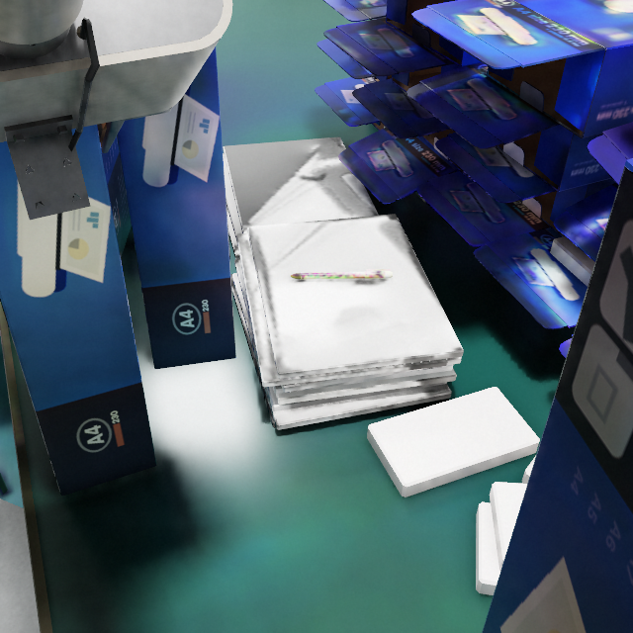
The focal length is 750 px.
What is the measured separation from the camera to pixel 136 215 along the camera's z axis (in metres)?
0.553

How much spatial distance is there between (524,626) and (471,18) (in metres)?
0.427

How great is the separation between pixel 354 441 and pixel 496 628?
0.259 m

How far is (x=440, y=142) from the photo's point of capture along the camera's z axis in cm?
70.5

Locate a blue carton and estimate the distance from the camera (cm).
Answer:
[175,298], 60.8 cm

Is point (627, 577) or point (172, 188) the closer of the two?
point (627, 577)

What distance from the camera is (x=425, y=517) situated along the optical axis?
0.539m

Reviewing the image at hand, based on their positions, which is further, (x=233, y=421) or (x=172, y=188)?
(x=233, y=421)

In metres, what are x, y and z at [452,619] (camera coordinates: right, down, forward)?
(0.087, 0.195, 0.481)

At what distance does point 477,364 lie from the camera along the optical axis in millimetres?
663

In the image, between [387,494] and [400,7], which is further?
[400,7]

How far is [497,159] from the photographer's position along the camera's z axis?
26.56 inches

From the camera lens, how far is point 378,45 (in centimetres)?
69.4

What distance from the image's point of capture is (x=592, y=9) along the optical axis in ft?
1.865

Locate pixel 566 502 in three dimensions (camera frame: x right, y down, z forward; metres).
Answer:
(0.087, 0.065, 0.261)

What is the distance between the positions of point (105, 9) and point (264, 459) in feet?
1.255

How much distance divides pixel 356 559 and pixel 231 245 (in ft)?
1.277

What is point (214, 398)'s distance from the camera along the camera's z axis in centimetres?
62.6
